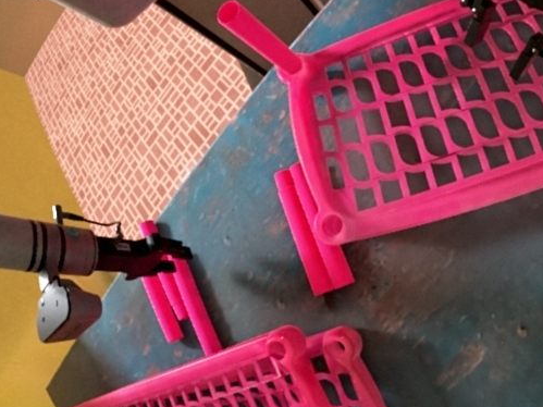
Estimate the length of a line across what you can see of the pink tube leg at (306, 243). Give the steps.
True size ≈ 16.7 cm
Opposite edges: (280, 171), (324, 292)
Size in pixels = √((324 − 280)² + (292 − 171)²) = 129 px
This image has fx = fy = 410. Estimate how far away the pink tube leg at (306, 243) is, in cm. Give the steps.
Depth = focal length × true size ÷ size in pixels = 410 × 16.7 ÷ 129 = 53.1 cm
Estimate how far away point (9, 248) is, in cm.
31.4
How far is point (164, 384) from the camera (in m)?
0.525
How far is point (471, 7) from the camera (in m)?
0.261
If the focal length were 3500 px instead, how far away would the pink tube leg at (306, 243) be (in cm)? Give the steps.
Depth = focal length × true size ÷ size in pixels = 3500 × 16.7 ÷ 129 = 453.1 cm
